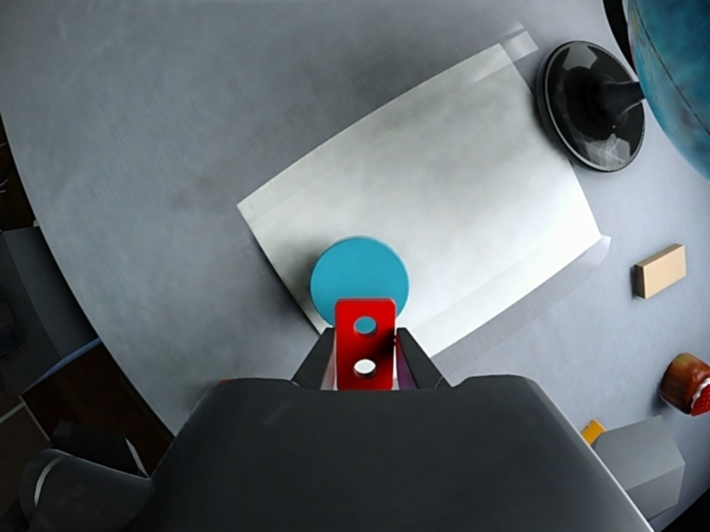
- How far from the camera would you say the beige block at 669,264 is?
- roughly 206 millimeters
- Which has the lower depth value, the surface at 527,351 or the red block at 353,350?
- the red block at 353,350
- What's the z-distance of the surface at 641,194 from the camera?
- roughly 208 millimeters
